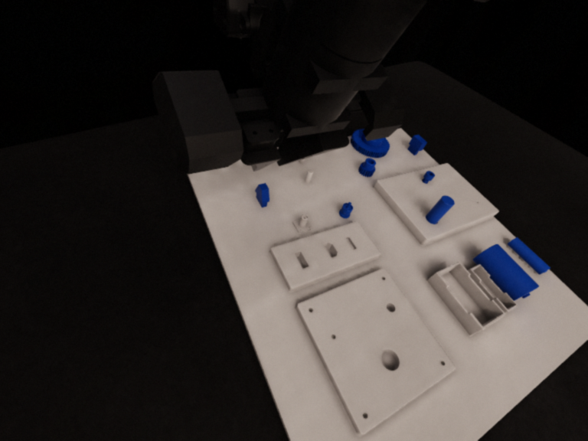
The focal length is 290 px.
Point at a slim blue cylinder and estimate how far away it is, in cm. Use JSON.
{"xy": [539, 262], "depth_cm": 35.8}
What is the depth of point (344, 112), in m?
0.203
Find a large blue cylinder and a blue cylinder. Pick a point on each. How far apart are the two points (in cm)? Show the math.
Large blue cylinder: pixel (498, 269), depth ≈ 32.2 cm
Blue cylinder: pixel (439, 208), depth ≈ 34.5 cm
Offset in the image plane ≈ 8.8 cm
Depth offset = 34.5 - 32.2 = 2.3 cm
Total distance = sqrt(offset in the image plane^2 + depth offset^2) = sqrt(8.8^2 + 2.3^2) = 9.1 cm
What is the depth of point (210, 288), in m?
0.276
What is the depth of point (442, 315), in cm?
30.0
